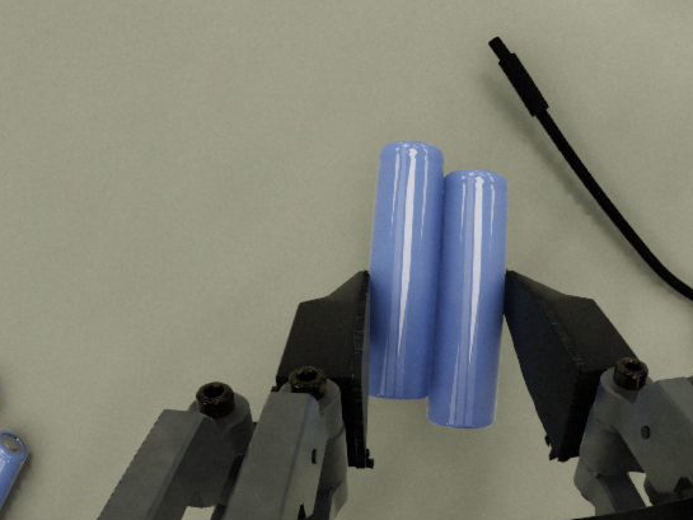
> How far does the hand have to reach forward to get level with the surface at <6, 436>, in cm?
About 0.6 centimeters.
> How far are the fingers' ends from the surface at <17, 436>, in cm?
About 19.9 centimeters.
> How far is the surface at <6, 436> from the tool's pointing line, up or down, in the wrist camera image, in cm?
7.9 centimeters down.
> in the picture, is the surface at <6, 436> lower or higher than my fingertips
Lower.
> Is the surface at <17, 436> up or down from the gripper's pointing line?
Down.
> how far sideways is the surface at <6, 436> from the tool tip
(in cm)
18.3 centimeters to the left.
